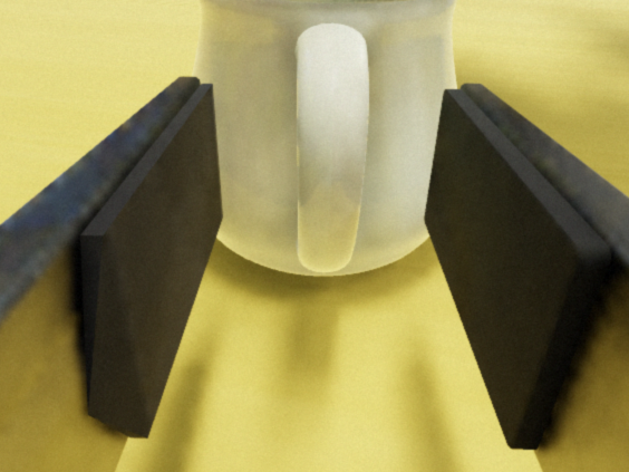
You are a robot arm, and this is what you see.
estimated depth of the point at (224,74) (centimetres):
10.4
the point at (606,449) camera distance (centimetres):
4.4
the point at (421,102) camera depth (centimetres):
10.5
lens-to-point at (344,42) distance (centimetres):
7.8
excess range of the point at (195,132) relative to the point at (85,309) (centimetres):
3.0
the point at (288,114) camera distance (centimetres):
10.0
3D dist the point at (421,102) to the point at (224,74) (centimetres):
4.4
